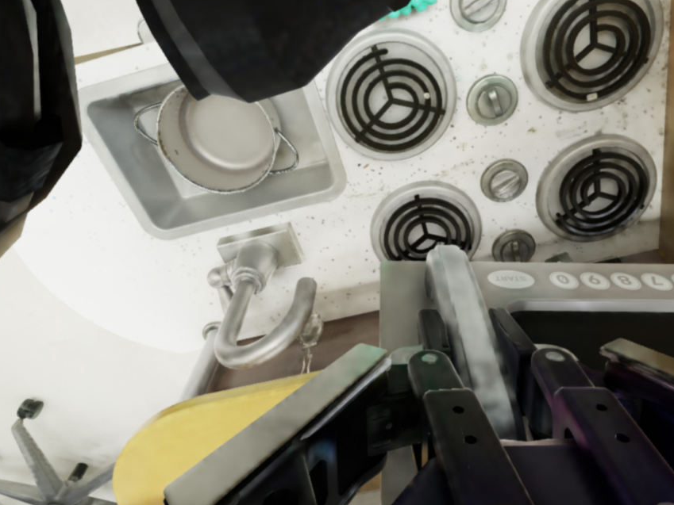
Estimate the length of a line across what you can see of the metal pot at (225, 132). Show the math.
True size ≈ 13.4 cm
Edge pixels: (167, 163), (274, 107)
Apparent size = √((274 - 167)² + (163 - 107)²) = 121 px
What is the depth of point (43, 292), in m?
1.244
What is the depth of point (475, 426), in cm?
8.3
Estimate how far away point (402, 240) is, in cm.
51.3
